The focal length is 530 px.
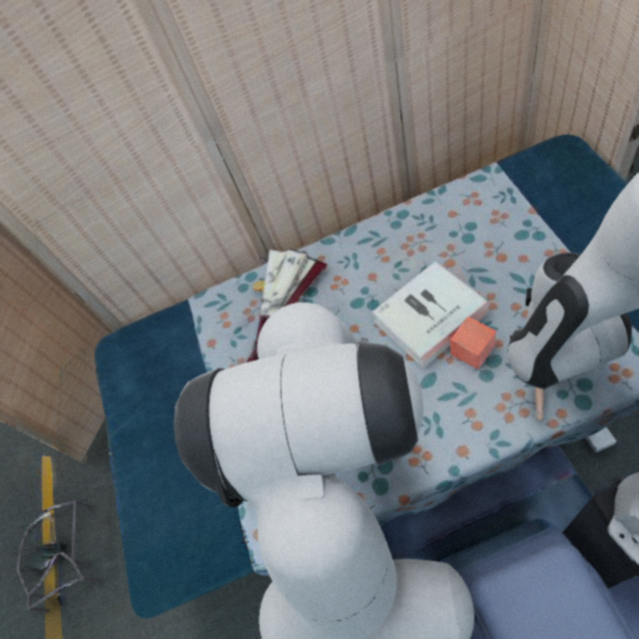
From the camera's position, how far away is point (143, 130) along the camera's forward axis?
1.169 metres

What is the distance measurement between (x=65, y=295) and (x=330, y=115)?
1143 millimetres

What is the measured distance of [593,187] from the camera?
1338 mm

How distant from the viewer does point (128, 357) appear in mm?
1377

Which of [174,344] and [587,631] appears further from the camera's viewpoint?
[174,344]

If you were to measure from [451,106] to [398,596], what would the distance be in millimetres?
1366

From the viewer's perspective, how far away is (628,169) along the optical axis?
1.349m

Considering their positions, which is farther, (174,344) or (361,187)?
(361,187)

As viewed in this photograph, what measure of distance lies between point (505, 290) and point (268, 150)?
0.684m

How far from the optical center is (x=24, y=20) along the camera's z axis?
0.925 metres

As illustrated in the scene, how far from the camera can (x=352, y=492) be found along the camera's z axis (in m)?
0.454

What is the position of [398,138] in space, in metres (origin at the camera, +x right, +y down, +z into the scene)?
(0.226, -0.516, 1.521)

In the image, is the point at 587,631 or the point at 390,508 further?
the point at 390,508

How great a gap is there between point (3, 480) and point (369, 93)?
200.9cm

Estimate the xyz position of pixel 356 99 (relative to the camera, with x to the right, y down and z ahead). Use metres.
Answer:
(0.096, -0.565, 1.369)

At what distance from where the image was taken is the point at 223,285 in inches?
56.51

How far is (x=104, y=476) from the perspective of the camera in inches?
80.64
